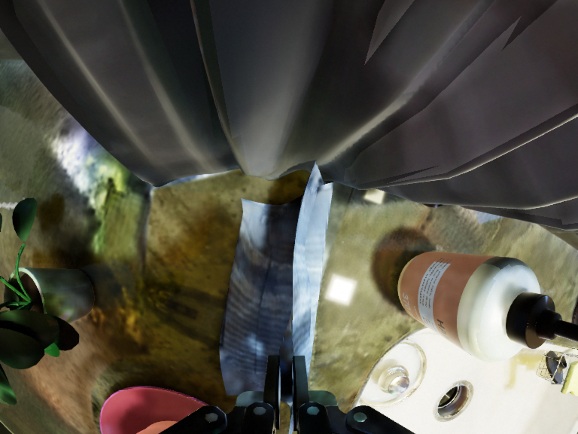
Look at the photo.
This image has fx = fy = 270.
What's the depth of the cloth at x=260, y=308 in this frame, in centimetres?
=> About 21.9 cm.
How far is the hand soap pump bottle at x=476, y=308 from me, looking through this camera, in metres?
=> About 0.118 m.
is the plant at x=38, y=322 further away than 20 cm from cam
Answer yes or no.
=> No.
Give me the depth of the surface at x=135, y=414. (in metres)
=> About 0.212 m.
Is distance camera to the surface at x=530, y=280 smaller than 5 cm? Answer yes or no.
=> No.
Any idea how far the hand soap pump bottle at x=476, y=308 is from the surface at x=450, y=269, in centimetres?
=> About 4.5 cm.
